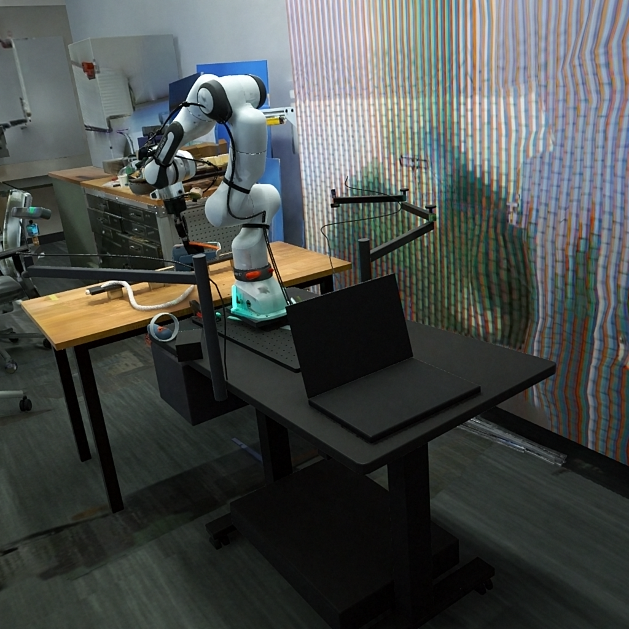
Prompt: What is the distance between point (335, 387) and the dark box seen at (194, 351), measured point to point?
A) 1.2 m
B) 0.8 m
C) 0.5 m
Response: C

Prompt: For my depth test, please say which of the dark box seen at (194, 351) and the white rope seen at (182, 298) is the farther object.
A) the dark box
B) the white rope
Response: B

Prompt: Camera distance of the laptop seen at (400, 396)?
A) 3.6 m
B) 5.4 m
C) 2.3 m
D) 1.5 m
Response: D

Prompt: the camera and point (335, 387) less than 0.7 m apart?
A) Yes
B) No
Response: B

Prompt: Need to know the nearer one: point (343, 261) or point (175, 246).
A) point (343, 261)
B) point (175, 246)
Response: B

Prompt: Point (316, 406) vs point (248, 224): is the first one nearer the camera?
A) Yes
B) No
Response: A

